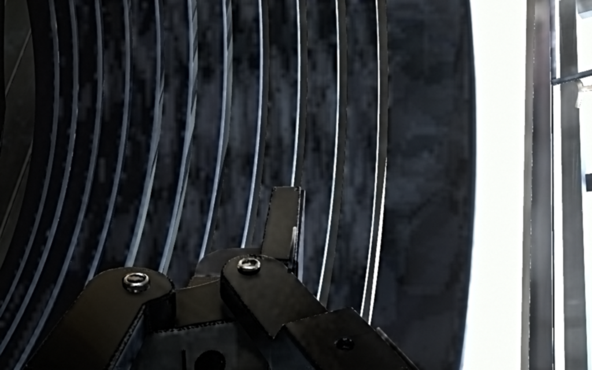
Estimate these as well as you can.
(1) in gripper-cam coordinates, is the point at column 106, row 255 an up move or a down move?
Solution: down
(2) Robot, is the point at column 274, row 46 under 0.4 m from your finger tips? Return a boolean.
Solution: true
(3) By how much should the gripper move forward to bring its tips level with the point at column 423, row 132 in metres? Roughly is fine.
Solution: 0.27
(4) Left or right of the gripper: the point at column 106, row 255?
Solution: left
(5) Along the gripper's pointing direction, would the point at column 106, row 255 lie beyond a 0.2 m advance? Return a boolean.
Solution: true
